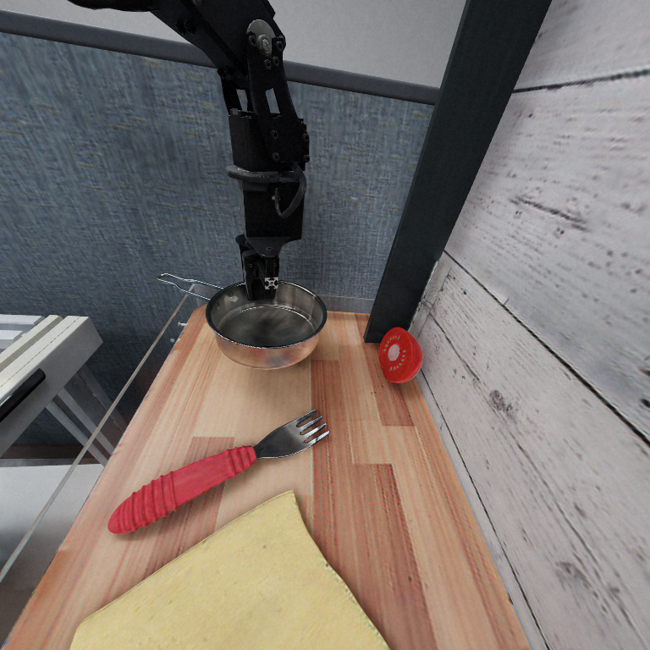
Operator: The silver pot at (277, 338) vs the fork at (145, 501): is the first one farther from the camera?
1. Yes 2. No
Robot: 1.
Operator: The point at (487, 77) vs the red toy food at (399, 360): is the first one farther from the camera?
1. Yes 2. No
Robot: 2.
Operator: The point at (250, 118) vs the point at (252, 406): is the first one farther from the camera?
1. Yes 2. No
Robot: 2.
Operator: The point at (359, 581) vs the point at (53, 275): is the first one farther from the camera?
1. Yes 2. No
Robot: 2.
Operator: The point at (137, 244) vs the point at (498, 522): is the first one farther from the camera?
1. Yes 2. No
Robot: 1.
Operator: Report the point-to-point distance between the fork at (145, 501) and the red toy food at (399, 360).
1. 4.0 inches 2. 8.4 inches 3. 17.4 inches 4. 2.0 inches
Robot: 2.
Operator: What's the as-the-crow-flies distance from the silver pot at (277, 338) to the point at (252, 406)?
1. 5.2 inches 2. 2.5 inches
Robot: 2.
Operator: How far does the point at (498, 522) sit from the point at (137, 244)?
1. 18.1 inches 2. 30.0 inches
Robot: 1.
